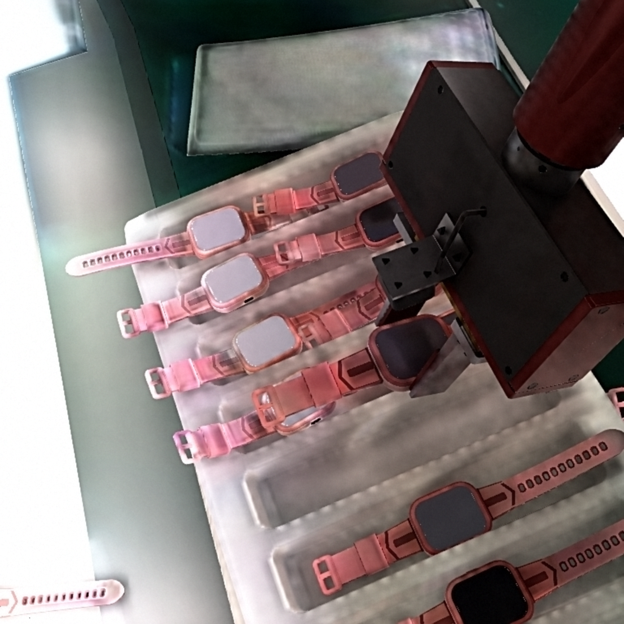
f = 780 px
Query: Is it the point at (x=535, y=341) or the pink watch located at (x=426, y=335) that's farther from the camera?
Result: The pink watch located at (x=426, y=335).
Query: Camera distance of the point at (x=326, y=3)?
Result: About 897 mm.
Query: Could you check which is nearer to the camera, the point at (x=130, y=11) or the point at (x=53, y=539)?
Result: The point at (x=53, y=539).
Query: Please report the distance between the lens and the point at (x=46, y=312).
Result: About 755 mm.
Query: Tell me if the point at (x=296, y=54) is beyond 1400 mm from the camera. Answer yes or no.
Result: No.
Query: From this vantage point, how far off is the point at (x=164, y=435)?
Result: About 673 mm.
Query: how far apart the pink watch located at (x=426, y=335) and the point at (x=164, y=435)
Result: About 291 mm.
